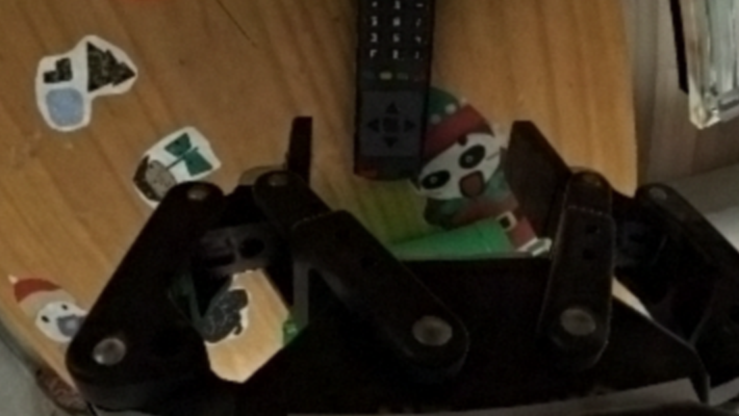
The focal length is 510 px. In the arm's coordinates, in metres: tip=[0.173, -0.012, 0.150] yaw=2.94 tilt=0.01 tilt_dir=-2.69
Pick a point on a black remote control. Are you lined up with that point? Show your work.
Black remote control: at (398, 121)
Going straight down, the gripper lands at: (390, 56)
Error right in the image ≈ 0.006 m
Error up in the image ≈ -0.034 m
Image right, in the arm's axes = (cos(yaw), sin(yaw)) = (cos(2.94), sin(2.94)) = (-0.980, 0.200)
Image up, in the arm's axes = (-sin(yaw), cos(yaw)) = (-0.200, -0.980)
Move = error right × image right + error up × image up = 0.006 × (-0.980, 0.200) + (-0.034) × (-0.200, -0.980) = (0.001, 0.035) m
Goal = tip + move = (0.173, -0.012) + (0.001, 0.035) = (0.174, 0.023) m
Distance to move = √(0.001² + 0.035²) = 0.035 m
Lined up (within 0.02 m)? 0.035 ≥ 0.02, so no
